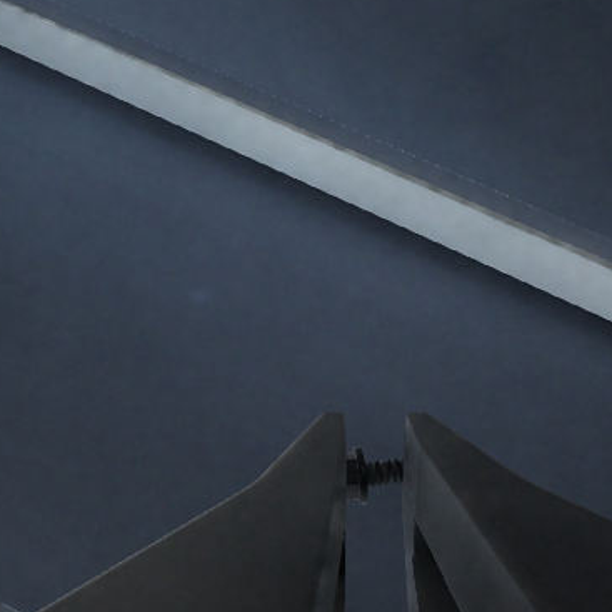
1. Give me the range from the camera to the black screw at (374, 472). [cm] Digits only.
10.8
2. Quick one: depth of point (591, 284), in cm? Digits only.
16.4
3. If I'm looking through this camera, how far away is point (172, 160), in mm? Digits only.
195
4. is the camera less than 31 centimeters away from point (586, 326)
Yes.
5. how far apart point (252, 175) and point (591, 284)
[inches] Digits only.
3.1
